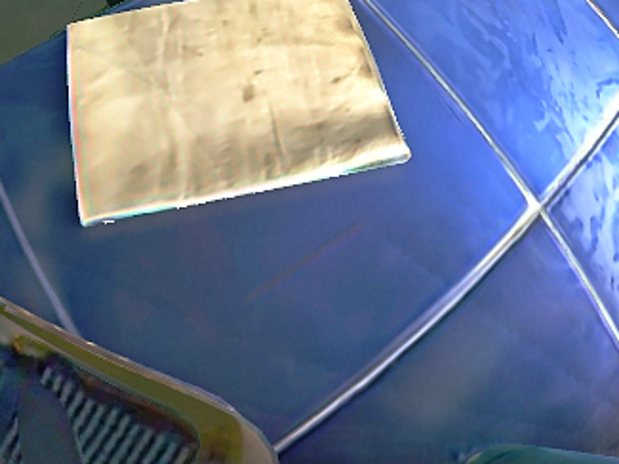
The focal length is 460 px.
**Question:** Tell me the distance from the viewpoint to pixel [357, 27]. Tell me briefly.
**Answer:** Pixel [357, 27] sits 31.0 cm from the camera.

**Question:** From where this photo was taken, how far away is the flat beige cloth near [231, 101]? Tell me briefly.
**Answer:** The flat beige cloth near [231, 101] has a depth from the camera of 27.0 cm.

**Question:** Between pixel [360, 162] and pixel [4, 451], which is further from where the shot was taken? Tell me briefly.
**Answer:** Comparing pixel [4, 451] with pixel [360, 162], the object at greater depth is pixel [360, 162].

**Question:** Please tell me the depth of pixel [229, 160] as seen from the camera. Tell me briefly.
**Answer:** The depth of pixel [229, 160] is 26.0 cm.

**Question:** Tell me how far into the scene pixel [259, 139] sits, measured from the camera. Tell me briefly.
**Answer:** The camera sees pixel [259, 139] at a depth of 26.8 cm.

**Question:** How much further from the lens than pixel [111, 375] is pixel [197, 75]? Tell me briefly.
**Answer:** Behind pixel [111, 375], at a greater camera distance, sits pixel [197, 75], by 5.4 cm.

